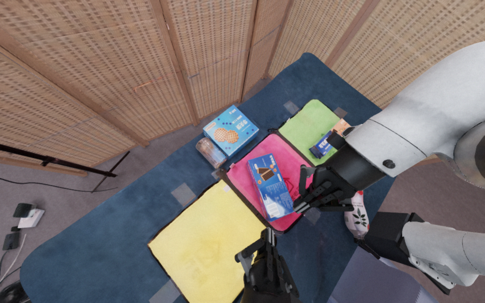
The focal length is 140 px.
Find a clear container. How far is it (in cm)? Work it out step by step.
Location: (218, 156)
Opposite edges: (203, 144), (222, 164)
Apparent span = sqrt((222 - 203)**2 + (164 - 144)**2) = 28 px
Real span ~ 10.3 cm
Depth = focal length * real span / apparent span = 140 * 10.3 / 28 = 51.5 cm
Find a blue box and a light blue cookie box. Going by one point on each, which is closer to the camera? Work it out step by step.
Blue box: pixel (270, 198), depth ~ 48.3 cm
Light blue cookie box: pixel (238, 129), depth ~ 55.7 cm
Compare the depths: 48.3 < 55.7
Answer: blue box
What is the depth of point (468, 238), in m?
0.423
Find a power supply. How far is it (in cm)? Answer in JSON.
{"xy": [11, 244], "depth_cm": 90.6}
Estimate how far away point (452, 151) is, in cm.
18.2
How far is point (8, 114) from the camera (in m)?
0.579
